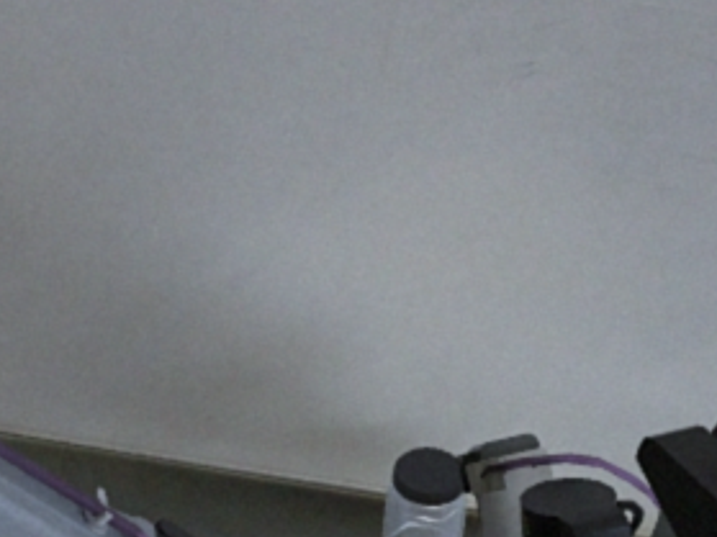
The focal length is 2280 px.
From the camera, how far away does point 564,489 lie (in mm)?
1337

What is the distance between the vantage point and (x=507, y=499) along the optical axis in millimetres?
1406

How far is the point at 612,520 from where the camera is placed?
1294mm

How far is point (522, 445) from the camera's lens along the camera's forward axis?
1.424m

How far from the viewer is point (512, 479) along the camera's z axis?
1409mm

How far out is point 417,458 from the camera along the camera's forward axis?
1544 mm

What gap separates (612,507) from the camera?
1307 mm
